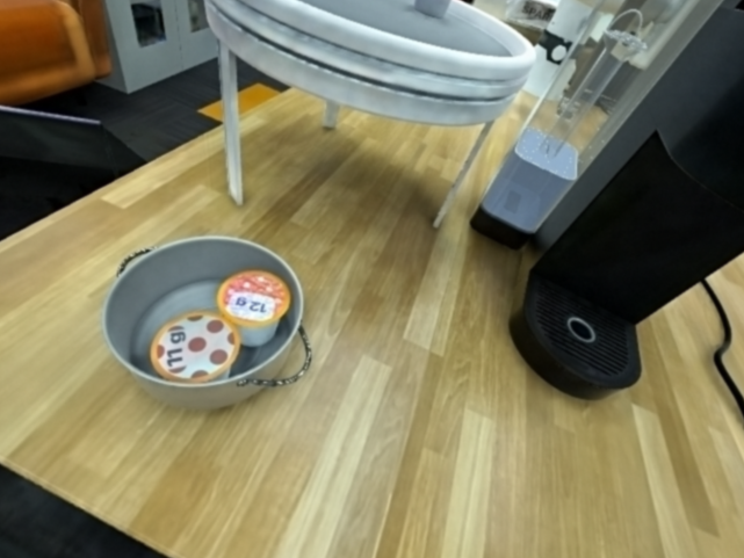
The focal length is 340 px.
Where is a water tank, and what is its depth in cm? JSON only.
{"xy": [636, 21], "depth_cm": 28.1}
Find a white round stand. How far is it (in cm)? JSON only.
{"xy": [372, 55], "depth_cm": 22.1}
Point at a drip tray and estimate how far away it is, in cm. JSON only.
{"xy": [600, 354], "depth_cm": 32.5}
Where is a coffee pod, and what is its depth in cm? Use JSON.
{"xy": [197, 359], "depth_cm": 21.2}
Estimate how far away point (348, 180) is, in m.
0.467
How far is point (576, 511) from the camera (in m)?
0.253
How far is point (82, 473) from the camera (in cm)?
19.8
